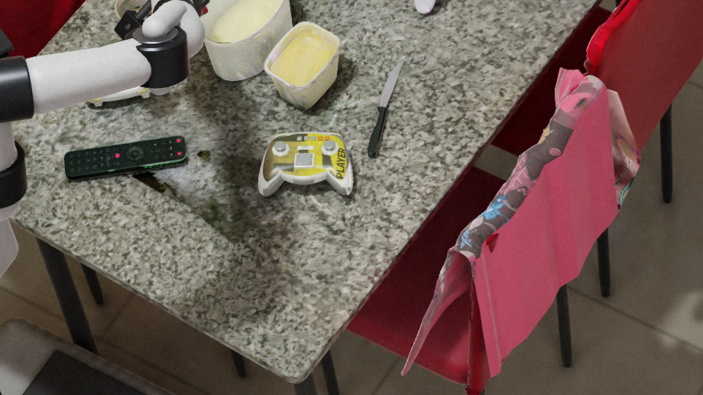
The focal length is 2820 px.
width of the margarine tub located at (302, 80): 0.11 m.
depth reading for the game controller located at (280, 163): 4.41 m.
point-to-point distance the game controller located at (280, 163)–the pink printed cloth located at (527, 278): 0.43 m.
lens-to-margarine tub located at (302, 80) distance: 4.48 m.
